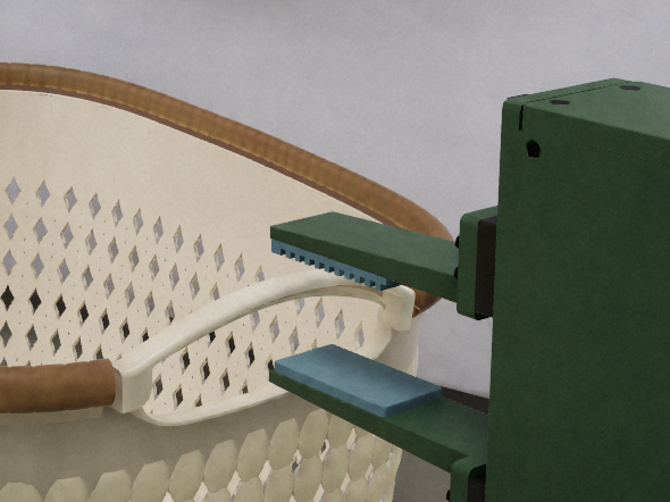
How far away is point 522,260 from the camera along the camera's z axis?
1.436 ft

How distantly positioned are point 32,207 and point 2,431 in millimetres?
292

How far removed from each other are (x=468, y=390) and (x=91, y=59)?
0.220 meters

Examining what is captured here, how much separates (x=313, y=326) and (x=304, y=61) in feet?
0.447

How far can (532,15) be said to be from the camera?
73.5 centimetres

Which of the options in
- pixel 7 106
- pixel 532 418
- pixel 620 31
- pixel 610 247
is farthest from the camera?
pixel 7 106

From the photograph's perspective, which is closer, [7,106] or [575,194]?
[575,194]

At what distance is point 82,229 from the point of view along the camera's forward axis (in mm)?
792

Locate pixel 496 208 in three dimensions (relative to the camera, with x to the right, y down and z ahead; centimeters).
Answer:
(4.0, -1.0, 46.0)

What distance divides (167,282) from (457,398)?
17.5 cm

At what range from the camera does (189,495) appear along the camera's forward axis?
0.554m

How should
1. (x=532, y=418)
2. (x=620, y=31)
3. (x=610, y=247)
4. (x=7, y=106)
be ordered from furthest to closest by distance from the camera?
1. (x=7, y=106)
2. (x=620, y=31)
3. (x=532, y=418)
4. (x=610, y=247)

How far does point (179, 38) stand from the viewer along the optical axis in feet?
2.640

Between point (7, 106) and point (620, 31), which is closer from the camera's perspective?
point (620, 31)

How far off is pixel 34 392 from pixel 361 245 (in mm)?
96

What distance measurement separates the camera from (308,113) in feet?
2.594

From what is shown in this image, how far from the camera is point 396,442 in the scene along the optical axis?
497 mm

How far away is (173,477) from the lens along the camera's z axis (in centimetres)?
54.7

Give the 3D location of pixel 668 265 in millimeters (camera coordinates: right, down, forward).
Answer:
(72, 3, 406)

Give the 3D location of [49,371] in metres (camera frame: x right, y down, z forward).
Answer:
(-0.077, 0.032, 0.503)

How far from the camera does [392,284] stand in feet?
1.606

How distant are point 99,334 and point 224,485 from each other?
0.245 metres
